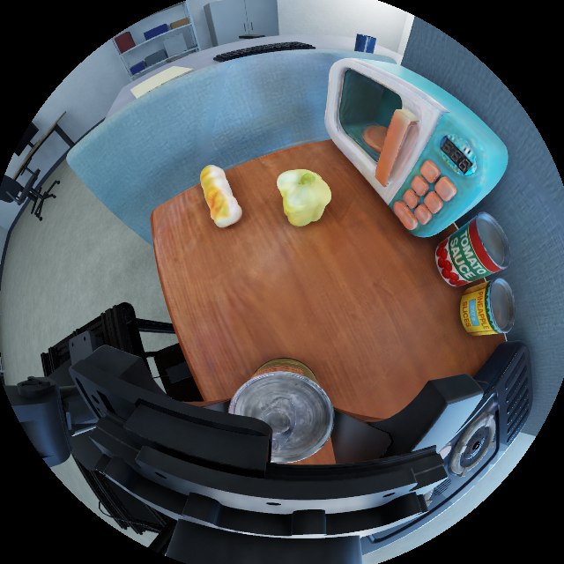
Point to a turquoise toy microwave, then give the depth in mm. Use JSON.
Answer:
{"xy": [424, 126], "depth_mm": 112}

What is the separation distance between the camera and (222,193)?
0.21 meters

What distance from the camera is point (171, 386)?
0.66m

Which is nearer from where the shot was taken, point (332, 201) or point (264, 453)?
point (264, 453)

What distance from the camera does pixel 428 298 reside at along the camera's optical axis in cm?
20.2

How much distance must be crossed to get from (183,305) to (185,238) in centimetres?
8.3

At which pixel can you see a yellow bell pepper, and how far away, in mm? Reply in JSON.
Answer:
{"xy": [305, 194], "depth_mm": 173}

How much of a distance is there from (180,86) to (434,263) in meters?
0.43

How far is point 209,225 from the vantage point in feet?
0.77

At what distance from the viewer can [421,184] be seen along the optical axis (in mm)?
151

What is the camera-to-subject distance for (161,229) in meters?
0.24

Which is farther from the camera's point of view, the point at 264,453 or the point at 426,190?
the point at 426,190

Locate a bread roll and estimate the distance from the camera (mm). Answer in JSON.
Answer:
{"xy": [217, 185], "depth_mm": 214}

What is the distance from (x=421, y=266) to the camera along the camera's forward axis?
212mm

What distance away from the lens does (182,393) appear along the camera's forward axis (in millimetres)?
652

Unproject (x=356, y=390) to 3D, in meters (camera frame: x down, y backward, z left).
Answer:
(0.112, -0.182, -0.077)

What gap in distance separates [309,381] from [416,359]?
0.15 meters

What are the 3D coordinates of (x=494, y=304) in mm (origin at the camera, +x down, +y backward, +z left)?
(26, -146, -249)

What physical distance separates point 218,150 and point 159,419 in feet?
1.28
